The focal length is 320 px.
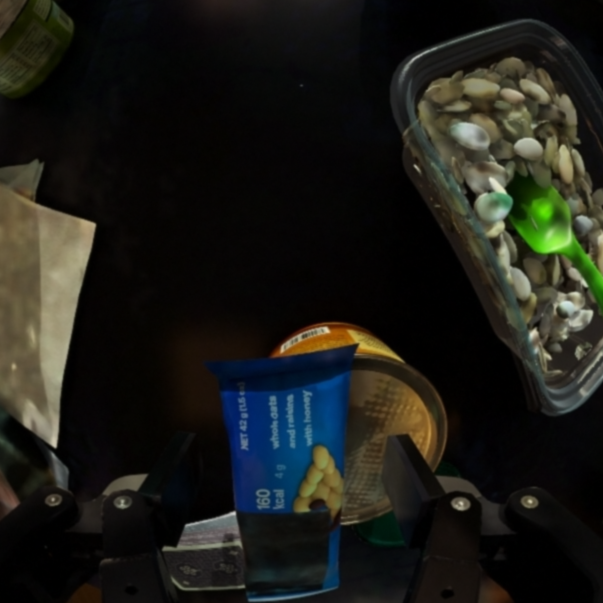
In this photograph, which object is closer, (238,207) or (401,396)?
(401,396)

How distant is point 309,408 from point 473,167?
0.120 meters

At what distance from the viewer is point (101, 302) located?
0.547 feet

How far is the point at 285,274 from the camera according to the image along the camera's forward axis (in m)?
0.168

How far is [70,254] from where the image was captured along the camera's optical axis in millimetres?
157

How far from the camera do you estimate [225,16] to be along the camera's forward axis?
14.4 centimetres

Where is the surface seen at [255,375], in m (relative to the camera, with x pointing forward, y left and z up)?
(0.105, 0.015, -0.025)

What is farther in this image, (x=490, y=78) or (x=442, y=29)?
(x=442, y=29)

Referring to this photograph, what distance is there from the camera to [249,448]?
102 millimetres

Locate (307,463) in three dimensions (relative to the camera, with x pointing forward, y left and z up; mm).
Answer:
(103, -2, -57)

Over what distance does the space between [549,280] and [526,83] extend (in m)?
0.106

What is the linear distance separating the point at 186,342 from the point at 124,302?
1.77 inches

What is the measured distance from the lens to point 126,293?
16.6cm

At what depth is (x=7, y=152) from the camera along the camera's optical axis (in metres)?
0.148

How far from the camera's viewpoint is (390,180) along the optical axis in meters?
0.163

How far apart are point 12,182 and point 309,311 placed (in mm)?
230

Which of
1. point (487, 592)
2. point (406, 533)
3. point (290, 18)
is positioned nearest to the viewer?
point (406, 533)
